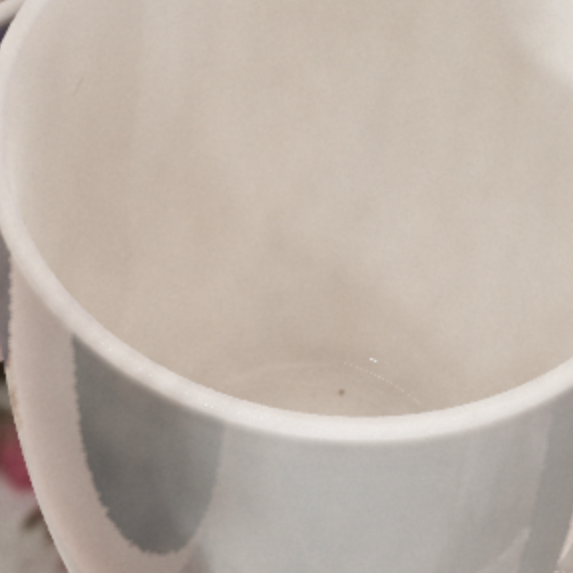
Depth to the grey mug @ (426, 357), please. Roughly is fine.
Depth: 0.43 m.
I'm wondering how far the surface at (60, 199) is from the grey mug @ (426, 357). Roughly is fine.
Roughly 0.07 m in a straight line.
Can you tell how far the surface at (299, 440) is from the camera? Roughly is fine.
I'd say 0.33 m.
